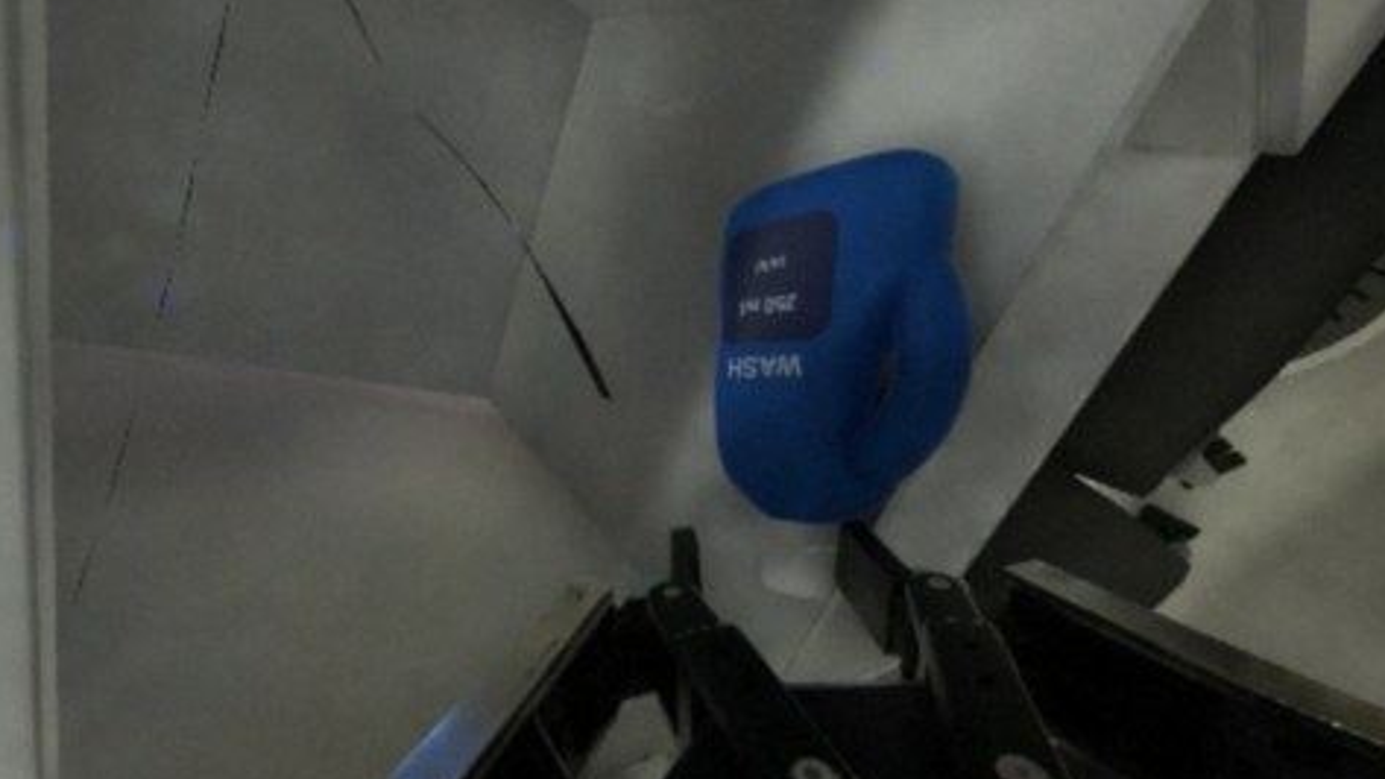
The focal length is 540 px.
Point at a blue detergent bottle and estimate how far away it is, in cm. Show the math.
Pixel: (803, 429)
Edges: (844, 161), (844, 521)
Size in pixels = 521 - 161 = 360 px
Physical size ≈ 9.9 cm
Depth = focal length × physical size / size in pixels = 540 × 9.9 / 360 = 14.8 cm
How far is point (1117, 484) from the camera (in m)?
0.291
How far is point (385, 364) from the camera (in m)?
0.335
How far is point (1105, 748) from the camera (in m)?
0.100
